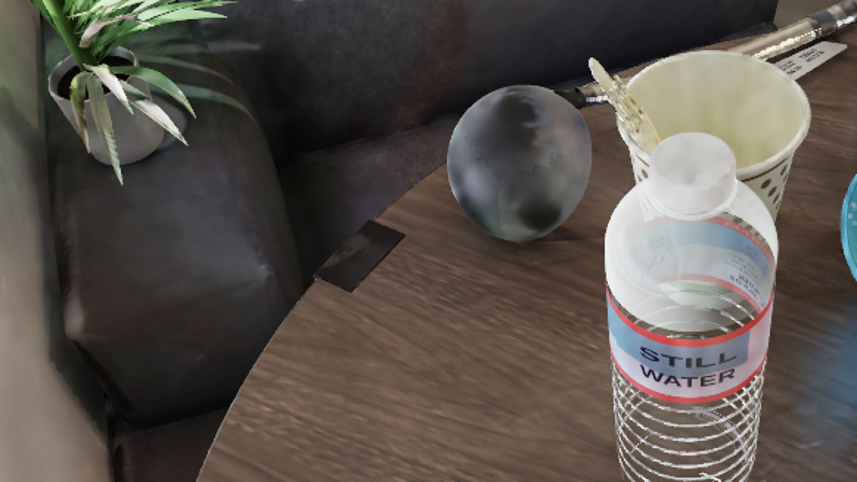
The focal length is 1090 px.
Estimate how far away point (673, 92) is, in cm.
54.4
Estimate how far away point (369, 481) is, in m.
0.53
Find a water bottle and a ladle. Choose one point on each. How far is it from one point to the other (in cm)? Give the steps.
Water bottle: pixel (717, 319), depth: about 38.3 cm
Ladle: pixel (500, 151), depth: about 57.6 cm
Gap in the image plane: about 12.5 cm
Depth gap = 57.6 - 38.3 = 19.3 cm
Total distance = sqrt(gap in the image plane^2 + depth gap^2) = sqrt(12.5^2 + 19.3^2) = 23.0 cm
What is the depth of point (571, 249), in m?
0.61
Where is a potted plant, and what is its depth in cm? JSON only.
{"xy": [92, 80], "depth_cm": 128.1}
